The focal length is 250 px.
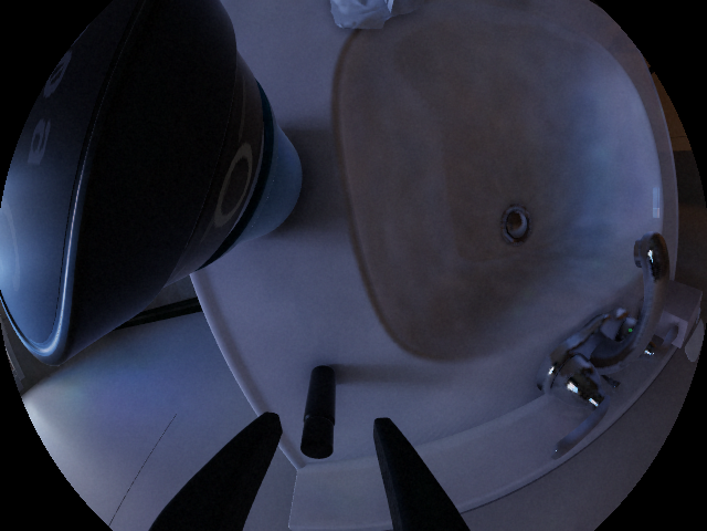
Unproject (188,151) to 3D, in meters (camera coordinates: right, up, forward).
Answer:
(-0.018, 0.013, 0.021)

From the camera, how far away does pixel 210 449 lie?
0.225m

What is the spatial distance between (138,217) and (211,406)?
438 millimetres

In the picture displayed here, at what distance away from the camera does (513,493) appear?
4.34 inches

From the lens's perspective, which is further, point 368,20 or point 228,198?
point 368,20

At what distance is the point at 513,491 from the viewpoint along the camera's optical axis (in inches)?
4.39

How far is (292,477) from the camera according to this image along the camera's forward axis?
0.612ft

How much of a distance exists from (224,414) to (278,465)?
5.81 inches

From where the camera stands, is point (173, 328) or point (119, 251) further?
point (173, 328)

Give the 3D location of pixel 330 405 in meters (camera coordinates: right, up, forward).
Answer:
(-0.012, -0.075, 0.117)

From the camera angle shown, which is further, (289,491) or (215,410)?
(215,410)

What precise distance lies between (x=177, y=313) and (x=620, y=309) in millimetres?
1321

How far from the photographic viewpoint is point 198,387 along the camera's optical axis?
0.371 meters

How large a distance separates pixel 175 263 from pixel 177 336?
87.3cm

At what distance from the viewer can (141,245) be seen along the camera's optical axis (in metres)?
0.020

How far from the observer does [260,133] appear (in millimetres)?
45

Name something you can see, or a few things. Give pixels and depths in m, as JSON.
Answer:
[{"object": "small black cylinder", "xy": [319, 422], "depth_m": 0.103}, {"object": "faucet", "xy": [602, 345], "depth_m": 0.136}]

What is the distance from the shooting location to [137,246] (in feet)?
0.062
